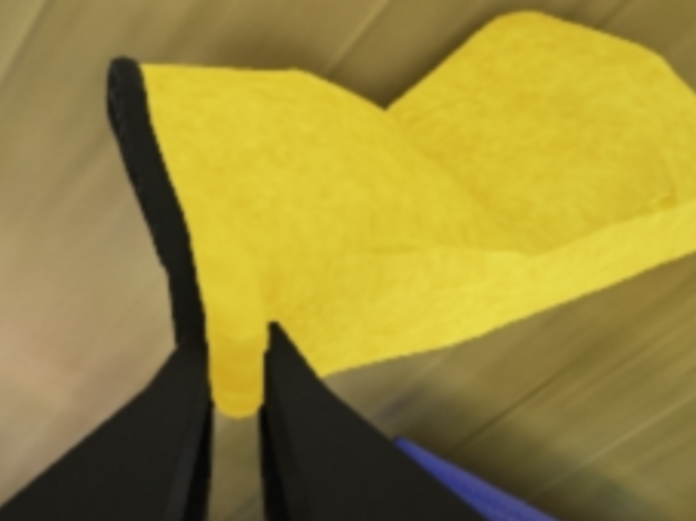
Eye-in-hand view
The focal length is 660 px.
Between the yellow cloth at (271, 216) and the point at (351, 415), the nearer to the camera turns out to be the point at (351, 415).
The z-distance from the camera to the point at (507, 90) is 18 cm.
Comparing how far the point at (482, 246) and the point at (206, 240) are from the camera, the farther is the point at (482, 246).
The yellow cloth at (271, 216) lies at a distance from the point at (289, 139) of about 2 cm.
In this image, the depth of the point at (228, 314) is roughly 10 cm.
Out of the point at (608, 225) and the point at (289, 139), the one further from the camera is the point at (608, 225).
